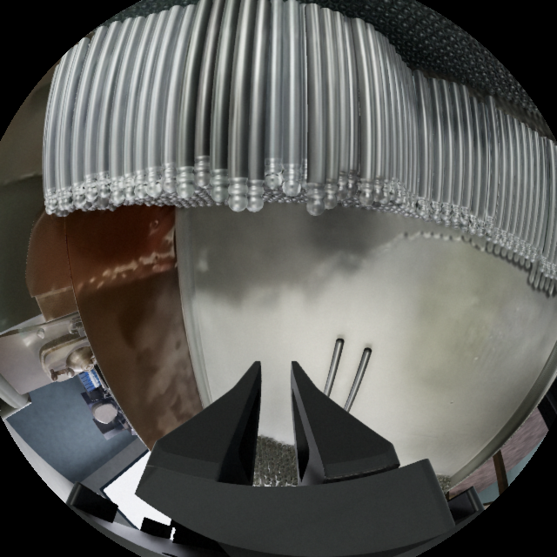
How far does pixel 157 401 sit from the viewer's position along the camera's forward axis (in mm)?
240

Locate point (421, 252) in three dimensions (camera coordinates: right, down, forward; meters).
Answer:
(0.141, -0.025, 0.177)

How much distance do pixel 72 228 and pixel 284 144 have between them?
19.0 cm

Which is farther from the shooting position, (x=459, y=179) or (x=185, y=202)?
(x=185, y=202)

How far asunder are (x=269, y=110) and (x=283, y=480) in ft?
1.540

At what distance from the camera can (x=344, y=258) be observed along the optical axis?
0.212 metres

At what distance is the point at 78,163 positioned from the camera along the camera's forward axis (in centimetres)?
7.3

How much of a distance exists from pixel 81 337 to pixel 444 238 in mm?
934

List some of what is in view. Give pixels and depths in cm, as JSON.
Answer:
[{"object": "metallic rod", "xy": [189, 117], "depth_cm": 7.6}]

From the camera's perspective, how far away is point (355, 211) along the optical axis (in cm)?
19.5

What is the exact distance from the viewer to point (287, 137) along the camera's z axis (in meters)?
0.086

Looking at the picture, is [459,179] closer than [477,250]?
Yes

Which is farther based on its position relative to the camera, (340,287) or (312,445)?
(340,287)

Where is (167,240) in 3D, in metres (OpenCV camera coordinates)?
(-0.136, -0.046, 0.235)

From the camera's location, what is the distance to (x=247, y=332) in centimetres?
28.3

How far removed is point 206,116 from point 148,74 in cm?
5.4

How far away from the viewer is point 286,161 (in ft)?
0.295

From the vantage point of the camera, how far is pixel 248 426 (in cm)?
8.3
